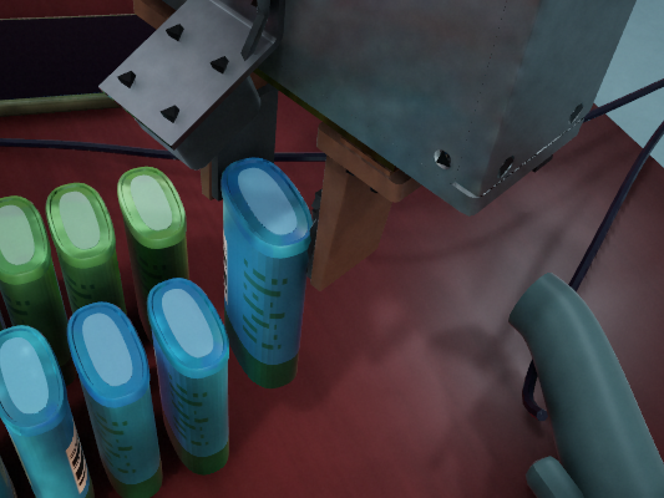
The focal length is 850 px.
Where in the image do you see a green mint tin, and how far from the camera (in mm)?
(94, 274), 308 mm

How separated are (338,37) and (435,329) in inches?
8.99

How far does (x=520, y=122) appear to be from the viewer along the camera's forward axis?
0.552ft

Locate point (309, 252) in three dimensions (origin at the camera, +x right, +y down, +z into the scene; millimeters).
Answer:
(-7, 1, 253)

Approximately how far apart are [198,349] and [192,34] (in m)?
0.117

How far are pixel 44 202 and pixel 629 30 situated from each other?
173.1 centimetres

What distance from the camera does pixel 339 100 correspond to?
0.191 meters

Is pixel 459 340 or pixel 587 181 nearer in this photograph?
pixel 459 340

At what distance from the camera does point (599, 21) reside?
0.168 m

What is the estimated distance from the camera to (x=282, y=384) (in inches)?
11.98

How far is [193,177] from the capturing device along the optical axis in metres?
0.439

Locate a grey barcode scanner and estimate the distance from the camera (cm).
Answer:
[582, 362], 32.3 cm

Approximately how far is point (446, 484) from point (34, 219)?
0.190 meters

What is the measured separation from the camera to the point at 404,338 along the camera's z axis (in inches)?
15.14

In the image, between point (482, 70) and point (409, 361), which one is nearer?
point (482, 70)

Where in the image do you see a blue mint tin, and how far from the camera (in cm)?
[29,420], 25.8 cm

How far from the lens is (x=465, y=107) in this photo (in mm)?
165

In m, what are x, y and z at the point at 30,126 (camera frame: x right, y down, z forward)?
(-0.163, -0.066, 0.454)

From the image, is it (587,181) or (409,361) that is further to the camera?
(587,181)

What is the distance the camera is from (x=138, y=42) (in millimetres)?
491
